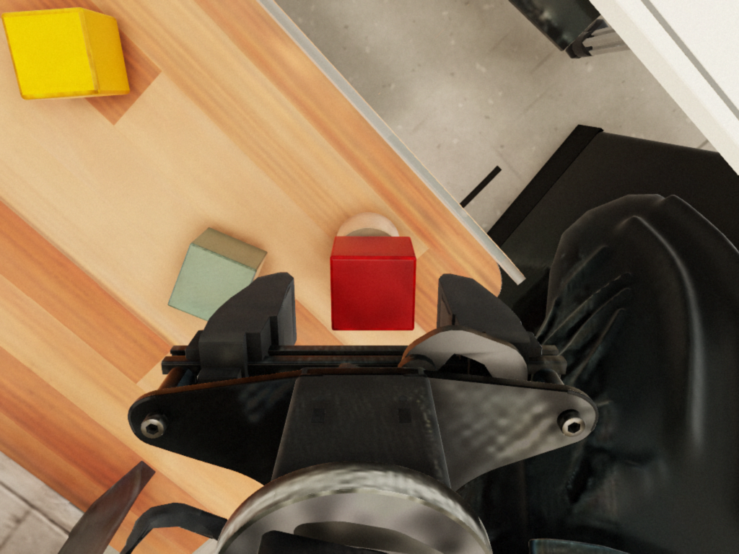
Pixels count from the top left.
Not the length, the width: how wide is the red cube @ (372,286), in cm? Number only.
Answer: 3.0
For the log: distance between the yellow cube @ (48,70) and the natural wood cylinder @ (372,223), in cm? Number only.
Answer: 13.1
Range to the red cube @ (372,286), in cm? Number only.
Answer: 20.2
